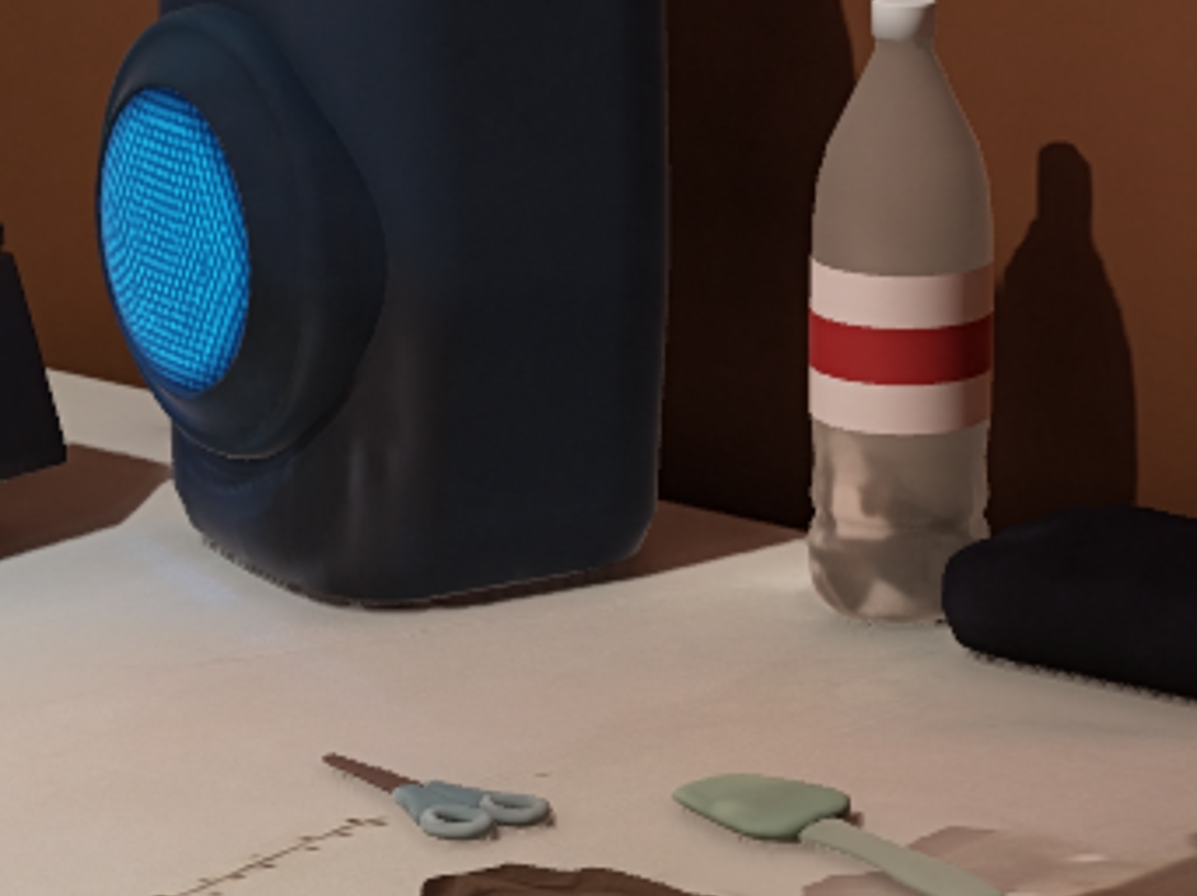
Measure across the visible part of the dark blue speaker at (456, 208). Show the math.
Actual size ≈ 28.1 cm
Opposite edges: (95, 208), (668, 208)
Size in the image = 668 - 95 = 573 px
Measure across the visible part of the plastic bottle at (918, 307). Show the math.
Actual size ≈ 8.8 cm
Opposite edges: (809, 307), (993, 307)
Size in the image = 993 - 809 = 184 px
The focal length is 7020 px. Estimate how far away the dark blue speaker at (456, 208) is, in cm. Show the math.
Depth = focal length · actual size / size in the image = 7020 · 28.1 / 573 = 344.3 cm
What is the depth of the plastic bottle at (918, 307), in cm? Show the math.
Depth = focal length · actual size / size in the image = 7020 · 8.8 / 184 = 335.7 cm
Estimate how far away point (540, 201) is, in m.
3.350
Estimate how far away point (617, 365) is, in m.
3.399
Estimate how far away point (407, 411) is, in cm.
334.4
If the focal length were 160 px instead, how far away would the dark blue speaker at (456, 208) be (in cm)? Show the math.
Depth = focal length · actual size / size in the image = 160 · 28.1 / 573 = 7.8 cm
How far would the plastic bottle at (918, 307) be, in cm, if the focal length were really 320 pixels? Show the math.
Depth = focal length · actual size / size in the image = 320 · 8.8 / 184 = 15.3 cm
